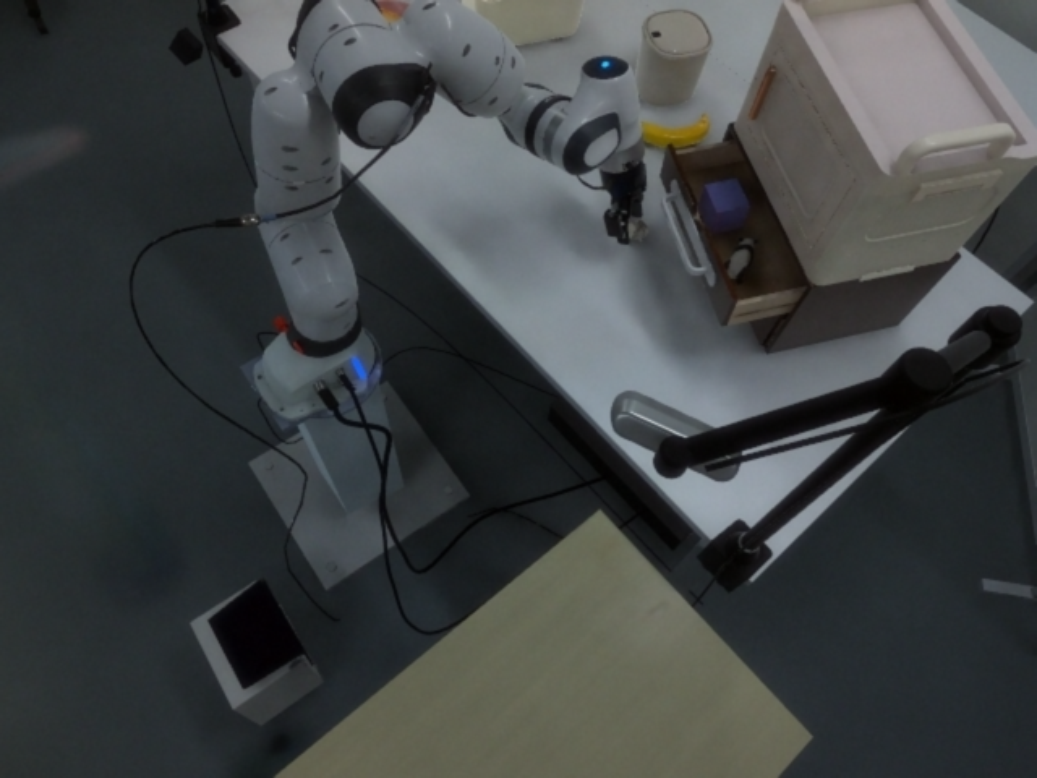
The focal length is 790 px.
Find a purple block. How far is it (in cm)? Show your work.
Position in the image: (731, 200)
Opposite edges: (717, 181), (729, 230)
Size in the image = √((729 - 717)² + (230 - 181)²) = 50 px
Physical size ≈ 8.4 cm
Distance from the camera = focal length × physical size / size in the image = 790 × 8.4 / 50 = 132.7 cm
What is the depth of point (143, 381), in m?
2.15
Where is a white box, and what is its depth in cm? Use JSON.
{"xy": [256, 702], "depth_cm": 164.5}
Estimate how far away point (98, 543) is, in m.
1.95
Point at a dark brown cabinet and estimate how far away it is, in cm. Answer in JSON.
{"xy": [775, 320], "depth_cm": 131.6}
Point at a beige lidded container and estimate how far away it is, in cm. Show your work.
Position in the image: (663, 41)
Opposite edges: (638, 53), (705, 63)
Size in the image = √((705 - 638)² + (63 - 53)²) = 68 px
Physical size ≈ 13.3 cm
Distance from the camera = focal length × physical size / size in the image = 790 × 13.3 / 68 = 154.5 cm
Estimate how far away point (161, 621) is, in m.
1.87
